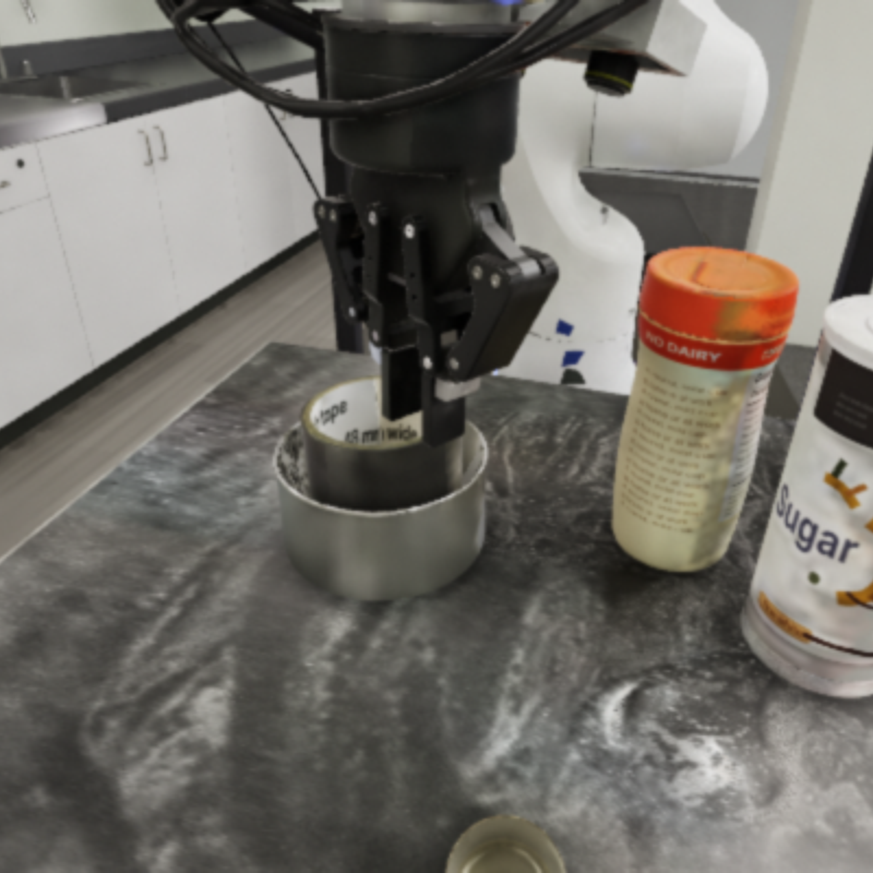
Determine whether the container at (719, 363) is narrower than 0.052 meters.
no

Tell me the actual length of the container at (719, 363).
about 0.18 meters

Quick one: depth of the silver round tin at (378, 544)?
about 0.39 meters

